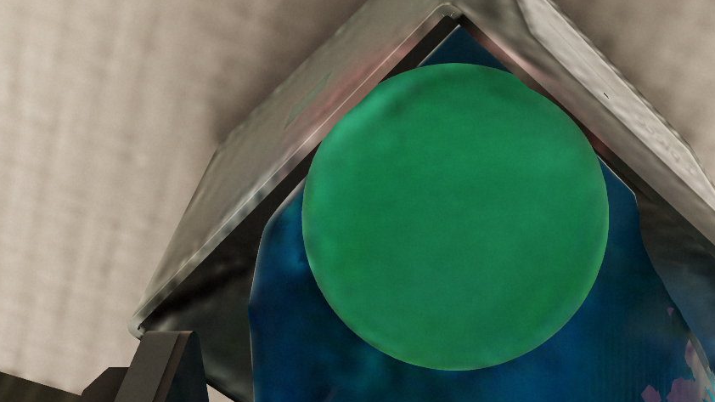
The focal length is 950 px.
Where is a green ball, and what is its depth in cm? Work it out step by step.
Location: (443, 276)
Edges: (348, 111), (563, 326)
Size in the image = √((563 - 348)² + (326 - 111)²) = 304 px
Physical size ≈ 5.7 cm
Depth = focal length × physical size / size in the image = 950 × 5.7 / 304 = 17.8 cm
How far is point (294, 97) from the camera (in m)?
0.24
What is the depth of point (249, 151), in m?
0.24
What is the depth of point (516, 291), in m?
0.17
